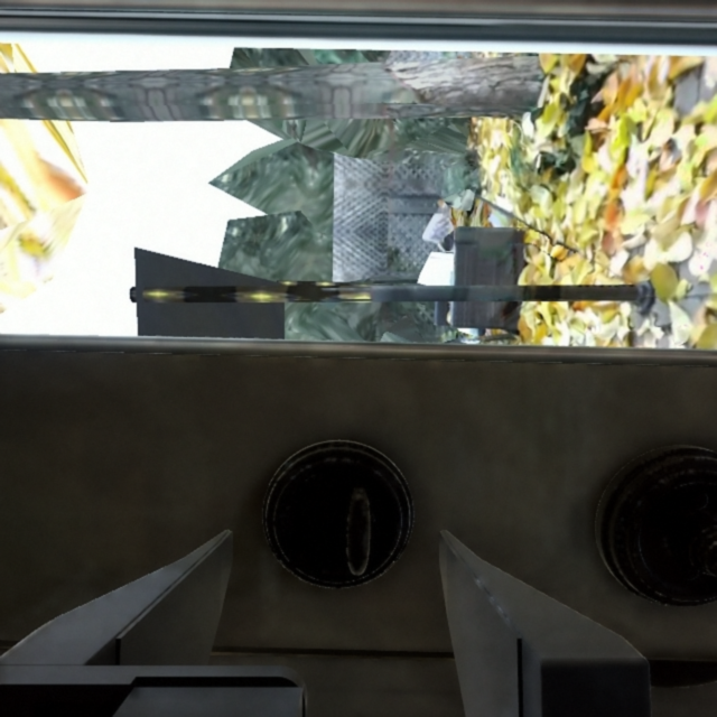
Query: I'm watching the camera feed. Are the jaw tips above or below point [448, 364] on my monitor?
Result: Below
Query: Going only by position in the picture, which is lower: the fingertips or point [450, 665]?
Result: Point [450, 665]
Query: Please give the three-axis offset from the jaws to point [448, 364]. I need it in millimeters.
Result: Right 45 millimeters / up 66 millimeters / forward 18 millimeters
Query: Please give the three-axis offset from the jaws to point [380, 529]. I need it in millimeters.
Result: Right 17 millimeters / up 0 millimeters / forward 20 millimeters
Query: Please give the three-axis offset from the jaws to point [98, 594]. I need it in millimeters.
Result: Left 106 millimeters / down 33 millimeters / forward 38 millimeters
